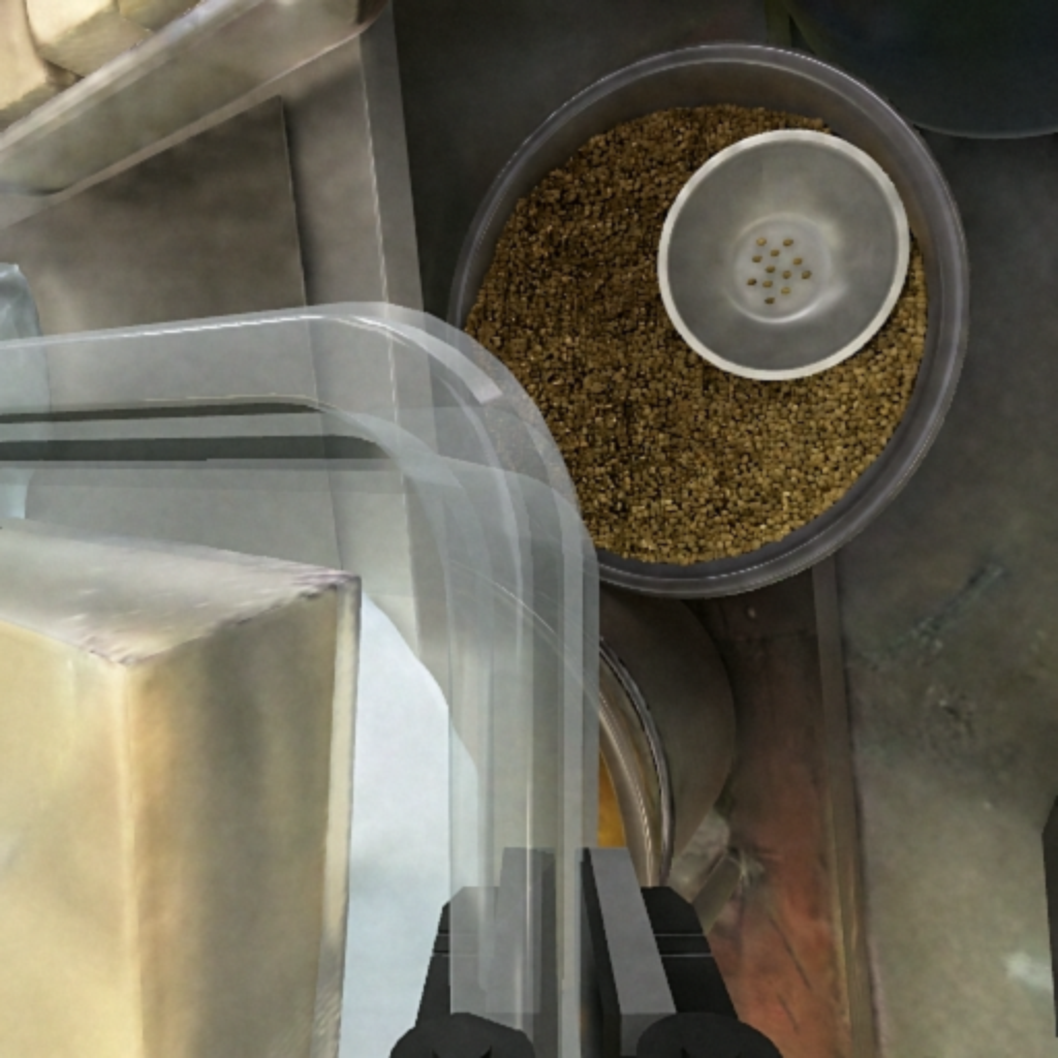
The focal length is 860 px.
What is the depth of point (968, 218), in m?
1.058
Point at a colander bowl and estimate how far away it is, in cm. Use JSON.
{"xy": [806, 335], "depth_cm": 95.4}
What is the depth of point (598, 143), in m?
0.994
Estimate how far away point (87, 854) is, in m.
0.110
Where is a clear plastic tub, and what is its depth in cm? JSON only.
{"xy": [172, 412], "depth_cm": 9.7}
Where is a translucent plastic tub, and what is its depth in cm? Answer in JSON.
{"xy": [228, 40], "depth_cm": 46.2}
